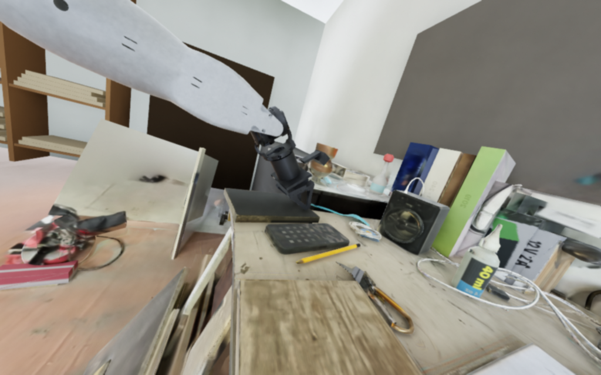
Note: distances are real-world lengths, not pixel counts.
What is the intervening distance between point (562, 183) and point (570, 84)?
0.891 ft

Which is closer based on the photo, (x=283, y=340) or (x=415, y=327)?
(x=283, y=340)

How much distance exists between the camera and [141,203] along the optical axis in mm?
1240

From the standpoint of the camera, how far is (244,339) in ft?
0.511

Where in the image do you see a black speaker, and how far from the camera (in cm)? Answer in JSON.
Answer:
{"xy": [408, 217], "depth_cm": 46.4}

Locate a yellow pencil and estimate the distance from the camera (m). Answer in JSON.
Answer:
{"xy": [320, 255], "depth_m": 0.324}

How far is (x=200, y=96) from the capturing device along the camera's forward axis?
0.927 feet

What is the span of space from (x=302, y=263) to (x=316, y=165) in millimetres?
332

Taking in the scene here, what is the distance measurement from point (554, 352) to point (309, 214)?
42.3 cm

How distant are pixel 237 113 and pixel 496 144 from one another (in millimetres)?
818

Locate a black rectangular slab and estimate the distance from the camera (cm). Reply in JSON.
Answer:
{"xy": [263, 208], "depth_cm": 42.1}

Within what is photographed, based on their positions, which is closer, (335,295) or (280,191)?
(335,295)

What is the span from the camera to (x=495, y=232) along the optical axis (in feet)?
1.076

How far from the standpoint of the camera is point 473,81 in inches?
28.78

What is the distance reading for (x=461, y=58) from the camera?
792 millimetres

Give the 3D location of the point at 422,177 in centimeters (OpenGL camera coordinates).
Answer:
(35.4, 3.0, -55.0)

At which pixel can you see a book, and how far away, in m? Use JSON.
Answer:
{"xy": [497, 162], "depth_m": 0.432}

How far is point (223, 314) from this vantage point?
34.8 cm

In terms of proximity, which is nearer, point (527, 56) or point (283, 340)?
point (283, 340)

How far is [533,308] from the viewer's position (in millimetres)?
366

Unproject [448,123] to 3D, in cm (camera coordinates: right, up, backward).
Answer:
(61.7, 26.6, -79.4)
